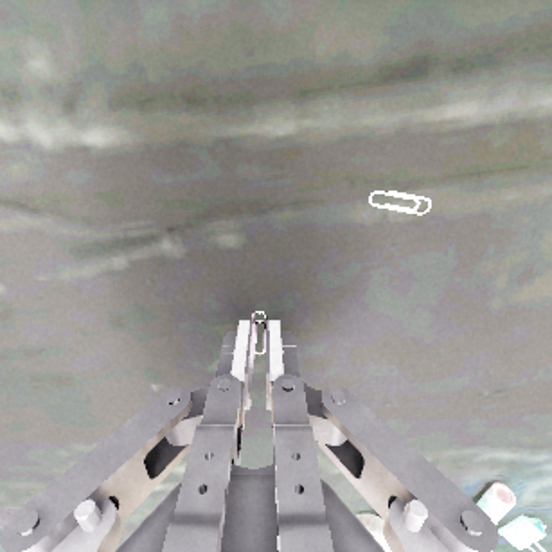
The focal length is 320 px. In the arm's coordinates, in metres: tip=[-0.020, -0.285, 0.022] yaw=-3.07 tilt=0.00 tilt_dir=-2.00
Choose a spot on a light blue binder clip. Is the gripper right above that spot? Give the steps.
Light blue binder clip: at (515, 534)
Spot straight below the gripper: (260, 318)
Offset right in the image ≈ 0.234 m
Offset up in the image ≈ -0.244 m
Image right, in the arm's axes = (cos(yaw), sin(yaw)) = (cos(-3.07), sin(-3.07)) = (-0.997, -0.072)
Image up, in the arm's axes = (-sin(yaw), cos(yaw)) = (0.072, -0.997)
Move = offset right × image right + offset up × image up = 0.234 × (-0.997, -0.072) + (-0.244) × (0.072, -0.997) = (-0.251, 0.226) m
Goal = tip + move = (-0.020, -0.285) + (-0.251, 0.226) = (-0.271, -0.059) m
Length of the move = √((-0.251)² + 0.226²) = 0.338 m
Lined up (within 0.02 m)? 0.338 ≥ 0.02, so no
